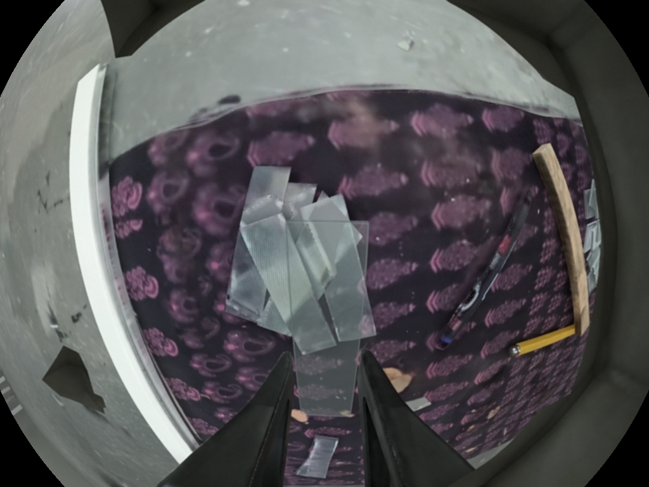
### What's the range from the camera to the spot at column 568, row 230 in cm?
13.3 cm

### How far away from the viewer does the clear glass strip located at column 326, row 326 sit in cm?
8.9 cm

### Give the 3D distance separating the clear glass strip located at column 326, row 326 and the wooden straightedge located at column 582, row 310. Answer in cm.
27.4 cm

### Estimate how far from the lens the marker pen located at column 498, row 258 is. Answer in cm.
14.3 cm

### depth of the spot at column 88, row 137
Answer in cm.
13.7 cm

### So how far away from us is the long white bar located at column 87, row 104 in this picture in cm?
13.2 cm

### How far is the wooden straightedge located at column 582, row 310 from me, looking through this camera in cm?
14.4 cm

